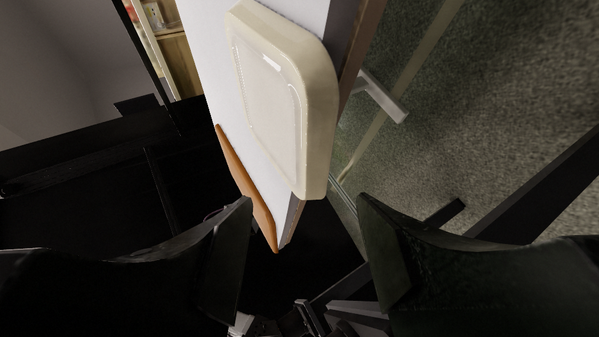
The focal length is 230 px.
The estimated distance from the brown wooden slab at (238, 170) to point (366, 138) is 761 millimeters.
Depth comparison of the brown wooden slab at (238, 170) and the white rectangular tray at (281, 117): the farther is the brown wooden slab.
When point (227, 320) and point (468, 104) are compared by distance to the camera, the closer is point (227, 320).
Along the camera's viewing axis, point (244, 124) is 391 millimeters out.
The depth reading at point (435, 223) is 773 millimeters.
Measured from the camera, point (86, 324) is 40 millimeters away.
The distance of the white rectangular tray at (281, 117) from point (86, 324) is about 153 millimeters.
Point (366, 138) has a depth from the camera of 1152 millimeters.
